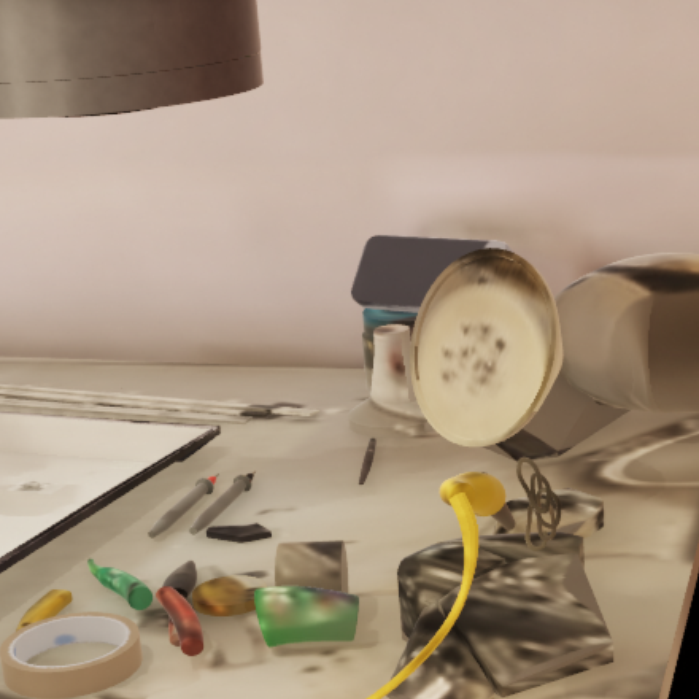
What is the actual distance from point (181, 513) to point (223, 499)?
0.116 feet

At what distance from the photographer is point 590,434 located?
53.84 inches

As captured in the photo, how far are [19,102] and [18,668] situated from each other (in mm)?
608

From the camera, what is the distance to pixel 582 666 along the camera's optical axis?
931mm

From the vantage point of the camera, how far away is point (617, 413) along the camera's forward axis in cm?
140.9

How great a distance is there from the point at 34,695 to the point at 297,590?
176 mm

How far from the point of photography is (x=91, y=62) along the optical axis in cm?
41.8

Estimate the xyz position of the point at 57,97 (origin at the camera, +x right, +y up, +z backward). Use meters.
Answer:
(-0.076, 0.066, -0.421)

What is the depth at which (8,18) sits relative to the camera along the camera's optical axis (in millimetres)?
417

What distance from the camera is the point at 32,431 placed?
1456 mm

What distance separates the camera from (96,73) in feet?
1.374

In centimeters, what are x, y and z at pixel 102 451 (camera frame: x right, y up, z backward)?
(-22.3, -9.4, -141.5)

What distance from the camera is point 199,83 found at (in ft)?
1.415

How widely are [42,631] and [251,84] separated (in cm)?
65.0
